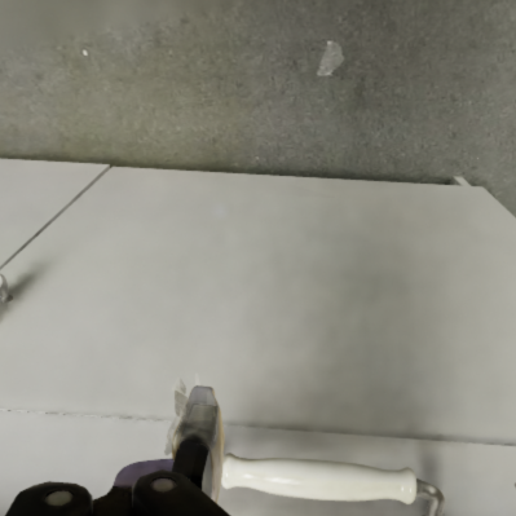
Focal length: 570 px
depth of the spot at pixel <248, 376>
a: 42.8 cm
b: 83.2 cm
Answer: a
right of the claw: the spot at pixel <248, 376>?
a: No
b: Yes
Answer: a
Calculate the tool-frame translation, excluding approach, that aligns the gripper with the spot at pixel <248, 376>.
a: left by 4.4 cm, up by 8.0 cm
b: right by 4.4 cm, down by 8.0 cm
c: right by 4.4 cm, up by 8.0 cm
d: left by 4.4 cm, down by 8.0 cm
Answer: d
